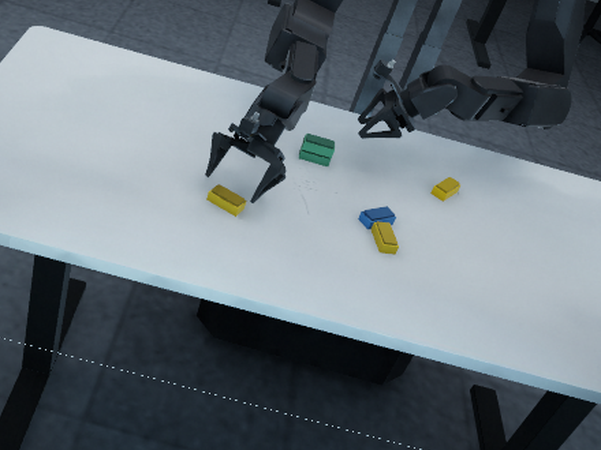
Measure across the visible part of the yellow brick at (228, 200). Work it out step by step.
Real size ≈ 6.9 cm
Edge pixels: (210, 190), (243, 209)
Size in pixels = √((243 - 210)² + (209 - 190)²) = 38 px
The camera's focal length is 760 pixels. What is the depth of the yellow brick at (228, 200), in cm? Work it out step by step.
Depth = focal length · real size / size in pixels = 760 · 6.9 / 38 = 138.0 cm
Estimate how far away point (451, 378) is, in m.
2.215
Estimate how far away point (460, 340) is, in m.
1.235
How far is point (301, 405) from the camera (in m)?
2.003
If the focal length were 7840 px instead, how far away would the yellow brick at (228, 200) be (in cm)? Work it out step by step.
Depth = focal length · real size / size in pixels = 7840 · 6.9 / 38 = 1423.6 cm
